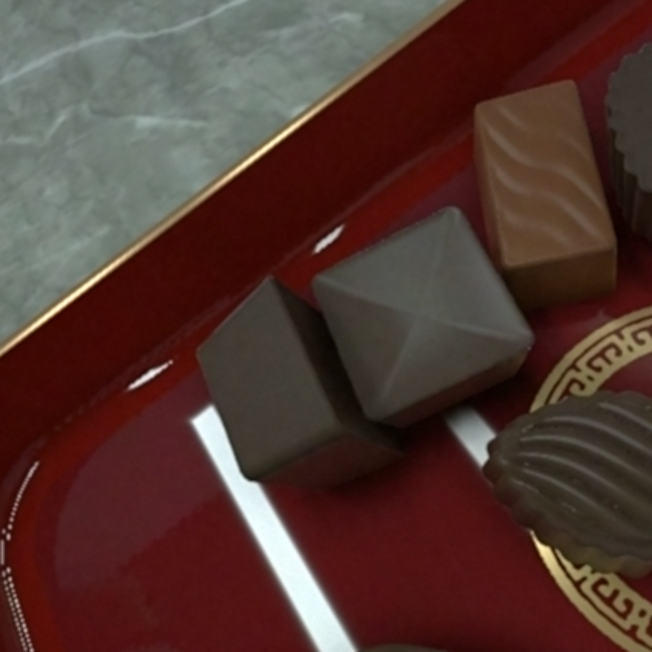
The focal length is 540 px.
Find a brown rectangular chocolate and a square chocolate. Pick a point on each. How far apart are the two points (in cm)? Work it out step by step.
Brown rectangular chocolate: pixel (536, 147), depth ≈ 8.7 cm
Square chocolate: pixel (422, 348), depth ≈ 8.1 cm
Difference across the image ≈ 3.8 cm
Depth difference = 8.7 − 8.1 = 0.6 cm
Total distance = √(difference across the image² + depth difference²) = √(3.8² + 0.6²) = 3.8 cm
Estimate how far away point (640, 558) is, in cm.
6.8
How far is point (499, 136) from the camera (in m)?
0.090
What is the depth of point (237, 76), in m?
0.134
